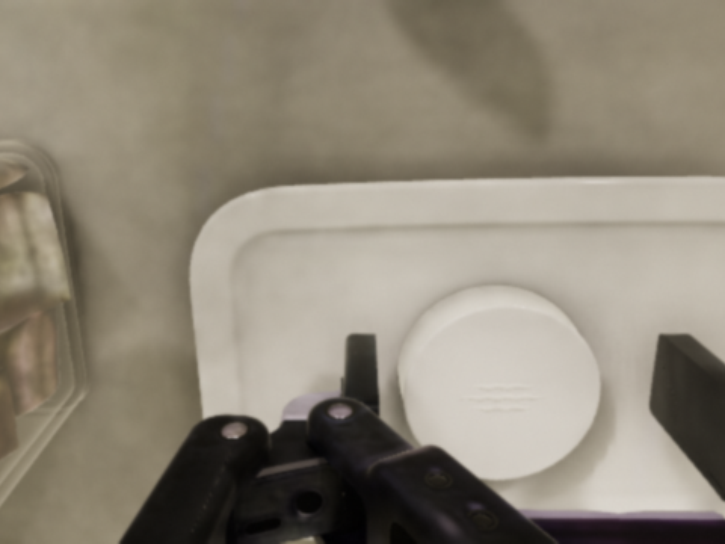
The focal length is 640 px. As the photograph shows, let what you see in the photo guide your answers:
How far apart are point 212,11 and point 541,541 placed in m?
0.16

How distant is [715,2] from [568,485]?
5.50 inches

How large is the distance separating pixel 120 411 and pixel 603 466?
153 mm

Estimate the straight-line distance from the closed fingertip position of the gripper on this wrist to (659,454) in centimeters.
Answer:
5.7

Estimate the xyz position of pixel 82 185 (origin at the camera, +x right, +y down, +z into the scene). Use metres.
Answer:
(-0.085, -0.026, 0.193)

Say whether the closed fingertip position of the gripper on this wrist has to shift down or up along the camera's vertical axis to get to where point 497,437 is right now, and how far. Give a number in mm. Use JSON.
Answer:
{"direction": "down", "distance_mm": 22}

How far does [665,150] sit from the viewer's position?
189mm

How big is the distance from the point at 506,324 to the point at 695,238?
0.05m

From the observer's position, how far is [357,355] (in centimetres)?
14.3

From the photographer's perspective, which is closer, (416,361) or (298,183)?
(416,361)

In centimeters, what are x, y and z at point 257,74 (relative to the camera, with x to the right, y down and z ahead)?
(-3.0, -5.7, 18.3)

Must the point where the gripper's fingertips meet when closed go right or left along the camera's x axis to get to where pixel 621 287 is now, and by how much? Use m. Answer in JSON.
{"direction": "right", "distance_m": 0.030}

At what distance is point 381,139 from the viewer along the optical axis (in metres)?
0.19

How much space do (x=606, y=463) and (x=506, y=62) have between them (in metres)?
0.12

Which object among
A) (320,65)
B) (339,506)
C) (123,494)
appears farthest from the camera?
(123,494)

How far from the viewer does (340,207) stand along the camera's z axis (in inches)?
6.38

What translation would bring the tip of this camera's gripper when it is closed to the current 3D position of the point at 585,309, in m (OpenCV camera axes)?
(0.021, -0.012, 0.004)

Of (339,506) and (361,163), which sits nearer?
(339,506)

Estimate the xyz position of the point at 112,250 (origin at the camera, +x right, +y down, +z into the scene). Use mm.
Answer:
(-78, -7, 198)

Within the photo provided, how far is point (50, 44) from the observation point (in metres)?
0.18

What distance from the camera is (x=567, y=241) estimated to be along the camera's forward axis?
166mm

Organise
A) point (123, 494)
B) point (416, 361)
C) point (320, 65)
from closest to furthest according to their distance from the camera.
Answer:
point (416, 361)
point (320, 65)
point (123, 494)

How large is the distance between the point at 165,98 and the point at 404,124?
0.07 metres

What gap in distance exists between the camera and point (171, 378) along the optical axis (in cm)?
21.1

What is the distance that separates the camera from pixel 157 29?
0.591ft

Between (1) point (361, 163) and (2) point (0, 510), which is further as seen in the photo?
(2) point (0, 510)

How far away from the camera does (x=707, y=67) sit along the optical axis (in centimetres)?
18.3
